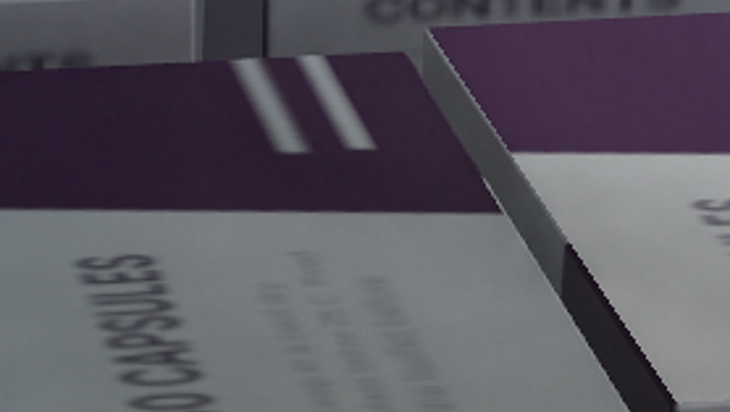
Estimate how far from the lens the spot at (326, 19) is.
65.4 cm
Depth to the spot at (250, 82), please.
61.3 cm
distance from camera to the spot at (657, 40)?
62.1 cm
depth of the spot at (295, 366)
52.8 cm
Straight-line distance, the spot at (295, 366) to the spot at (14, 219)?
5.3 cm
